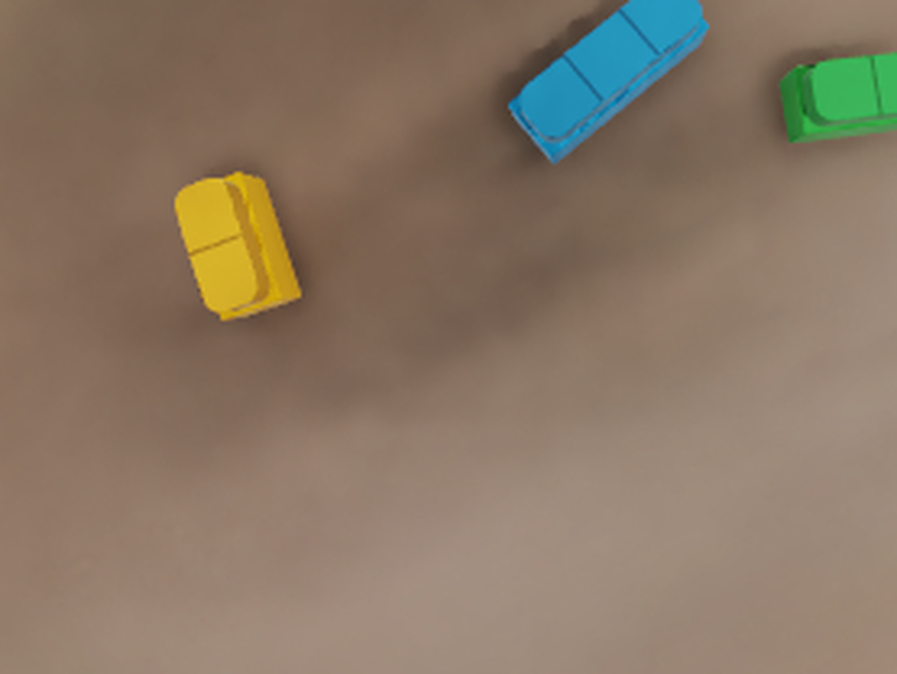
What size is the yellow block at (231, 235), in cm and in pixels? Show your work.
Actual size ~ 6.2 cm
Opposite edges: (212, 178), (256, 310)
Size in pixels = sqrt((256 - 212)**2 + (310 - 178)**2) = 139 px
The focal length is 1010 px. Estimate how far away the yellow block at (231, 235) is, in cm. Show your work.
Distance = focal length * actual size / size in pixels = 1010 * 6.2 / 139 = 45.1 cm
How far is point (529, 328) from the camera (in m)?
0.48
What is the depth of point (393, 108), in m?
0.49
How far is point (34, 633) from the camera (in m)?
0.48
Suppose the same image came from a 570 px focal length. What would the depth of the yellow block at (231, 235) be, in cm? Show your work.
Distance = focal length * actual size / size in pixels = 570 * 6.2 / 139 = 25.4 cm
